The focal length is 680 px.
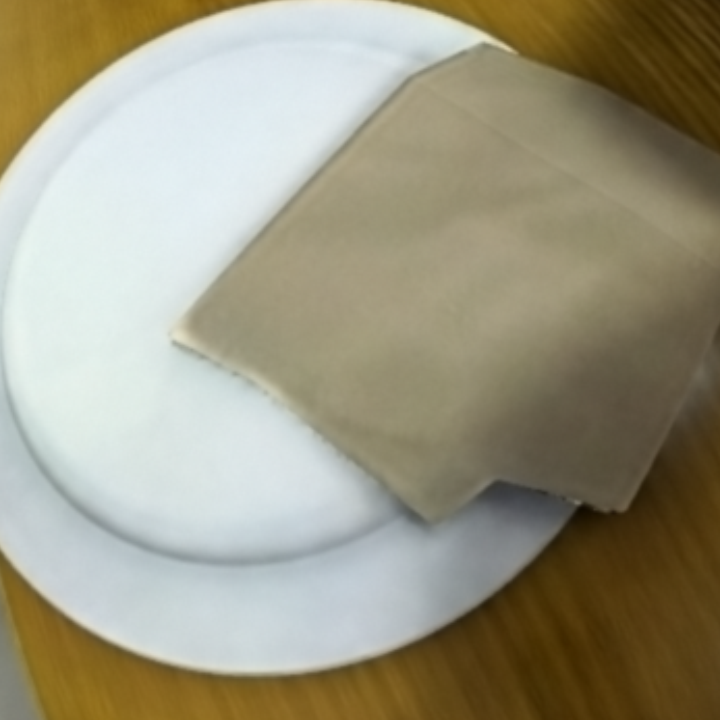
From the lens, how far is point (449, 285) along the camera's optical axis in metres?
0.140

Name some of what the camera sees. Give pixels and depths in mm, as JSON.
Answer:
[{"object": "white plate", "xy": [100, 457], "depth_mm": 141}, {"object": "brown square napkin", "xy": [413, 274], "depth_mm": 142}]

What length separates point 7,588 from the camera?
0.146 metres

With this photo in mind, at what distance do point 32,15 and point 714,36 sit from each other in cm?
24.0

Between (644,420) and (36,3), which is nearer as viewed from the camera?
(644,420)

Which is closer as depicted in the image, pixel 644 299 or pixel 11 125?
pixel 644 299

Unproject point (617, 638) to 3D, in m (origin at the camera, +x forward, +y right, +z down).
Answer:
(0.124, 0.052, 0.057)

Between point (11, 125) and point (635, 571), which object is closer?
point (635, 571)

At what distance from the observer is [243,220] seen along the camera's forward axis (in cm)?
15.6

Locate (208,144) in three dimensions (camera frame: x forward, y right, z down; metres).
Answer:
(0.165, -0.039, -0.055)

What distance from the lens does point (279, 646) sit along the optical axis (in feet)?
0.429

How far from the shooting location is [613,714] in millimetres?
119

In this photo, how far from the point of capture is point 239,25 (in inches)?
7.50

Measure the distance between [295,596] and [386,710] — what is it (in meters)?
0.030

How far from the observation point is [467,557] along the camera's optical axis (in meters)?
0.131

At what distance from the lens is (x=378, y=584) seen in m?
0.132

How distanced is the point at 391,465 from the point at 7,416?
0.099 meters

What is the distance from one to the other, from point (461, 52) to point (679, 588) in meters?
0.141
